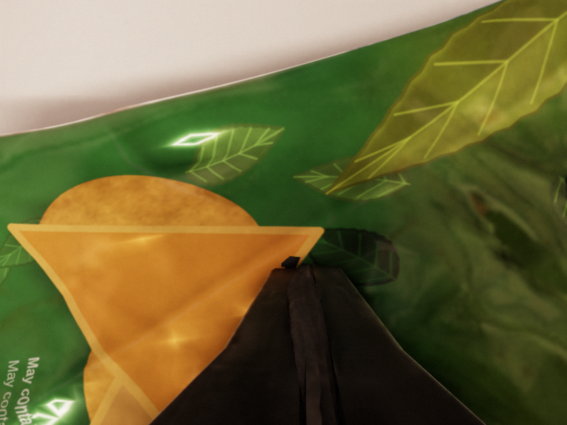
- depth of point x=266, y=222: 0.081 m
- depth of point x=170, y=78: 0.140 m
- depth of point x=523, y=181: 0.082 m
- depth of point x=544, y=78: 0.080 m
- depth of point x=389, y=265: 0.079 m
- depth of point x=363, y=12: 0.131 m
